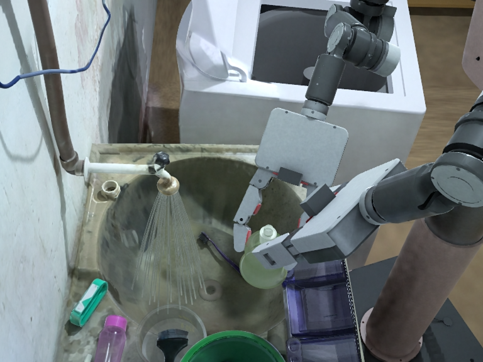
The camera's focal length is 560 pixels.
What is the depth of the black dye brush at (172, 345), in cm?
101.5
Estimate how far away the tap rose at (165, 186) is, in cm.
109.5
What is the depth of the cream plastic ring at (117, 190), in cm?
126.7
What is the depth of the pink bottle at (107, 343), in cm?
107.5
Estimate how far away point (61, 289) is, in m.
1.11
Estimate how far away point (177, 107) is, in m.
2.71
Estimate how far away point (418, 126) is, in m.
1.54
